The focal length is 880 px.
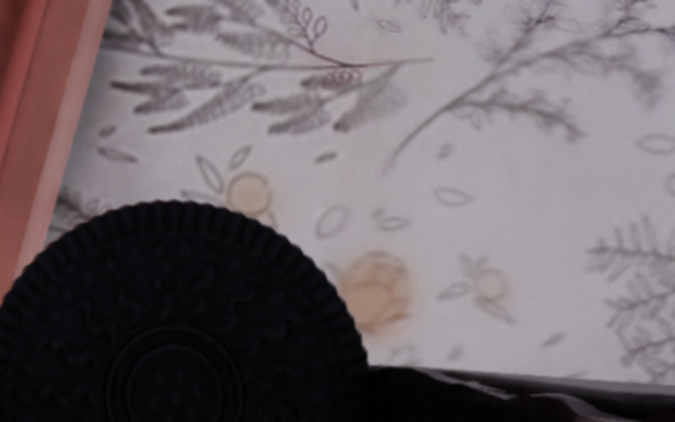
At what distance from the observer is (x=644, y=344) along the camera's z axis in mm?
246

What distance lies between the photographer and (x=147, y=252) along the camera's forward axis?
0.106 metres

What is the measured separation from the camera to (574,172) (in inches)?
9.38

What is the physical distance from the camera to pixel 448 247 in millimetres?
229

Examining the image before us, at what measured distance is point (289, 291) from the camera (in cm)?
10.8

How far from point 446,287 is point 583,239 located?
0.038 m

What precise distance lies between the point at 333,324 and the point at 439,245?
12.4 cm

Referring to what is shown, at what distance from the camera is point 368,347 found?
0.225 meters

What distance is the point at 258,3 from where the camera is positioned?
0.211 m

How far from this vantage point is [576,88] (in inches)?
9.34

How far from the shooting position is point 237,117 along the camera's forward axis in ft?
0.694

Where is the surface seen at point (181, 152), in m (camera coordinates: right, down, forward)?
(-0.037, -0.014, 0.208)

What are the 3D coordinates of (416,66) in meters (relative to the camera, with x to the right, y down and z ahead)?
(0.019, -0.036, 0.224)

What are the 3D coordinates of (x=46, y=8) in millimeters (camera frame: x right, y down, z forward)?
(-56, -39, 159)
